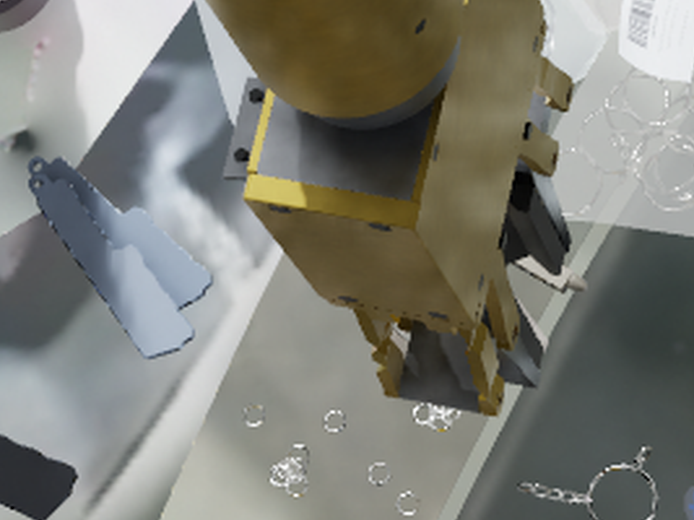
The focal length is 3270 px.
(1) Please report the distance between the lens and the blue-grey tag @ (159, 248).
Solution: 1199 millimeters
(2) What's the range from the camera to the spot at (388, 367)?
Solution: 861 millimeters
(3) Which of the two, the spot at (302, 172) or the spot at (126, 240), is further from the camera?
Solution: the spot at (126, 240)
